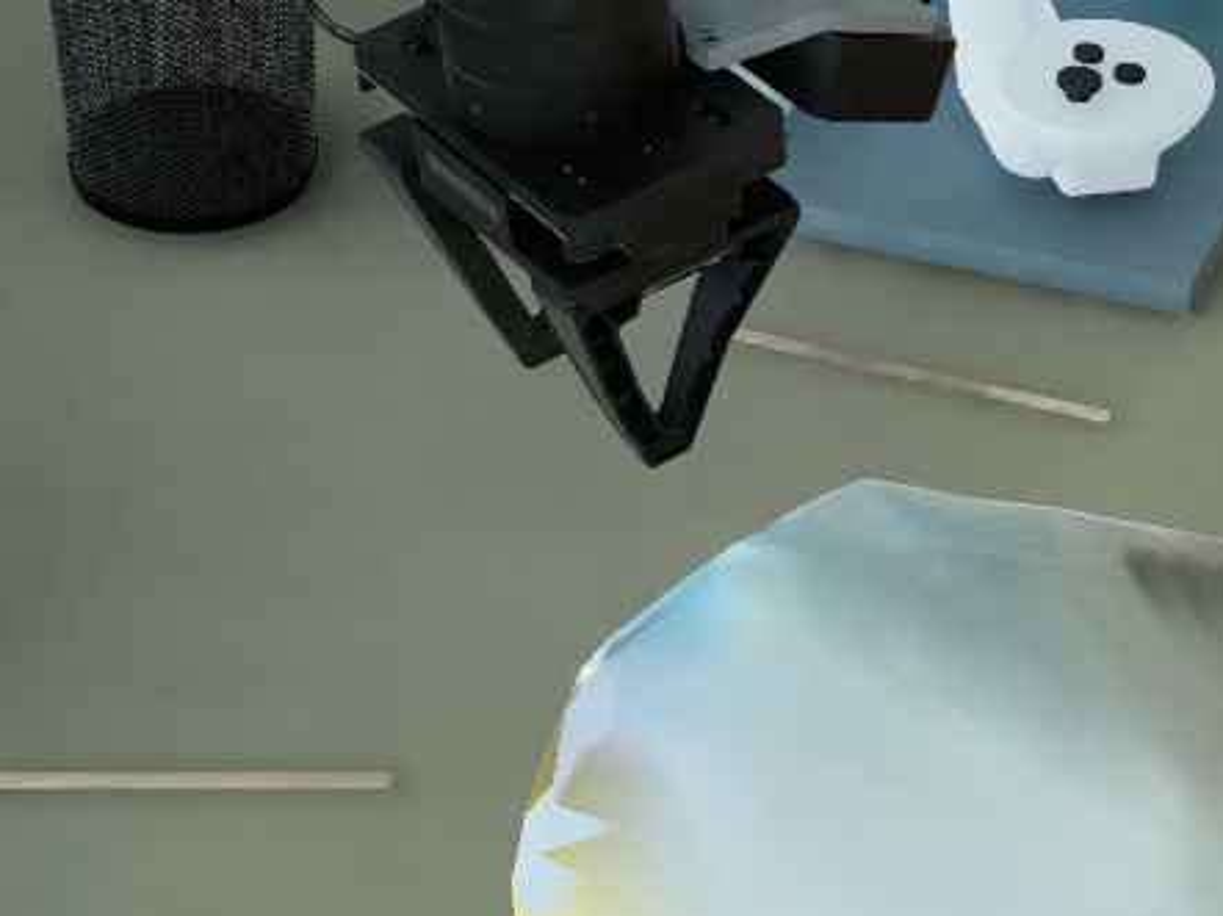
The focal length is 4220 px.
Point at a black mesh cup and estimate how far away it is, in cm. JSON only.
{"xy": [159, 156], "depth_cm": 141.3}
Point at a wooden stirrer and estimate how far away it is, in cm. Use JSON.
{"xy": [40, 784], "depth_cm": 116.3}
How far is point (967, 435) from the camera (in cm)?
131.1
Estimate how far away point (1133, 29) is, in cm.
140.9
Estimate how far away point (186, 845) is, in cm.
115.0
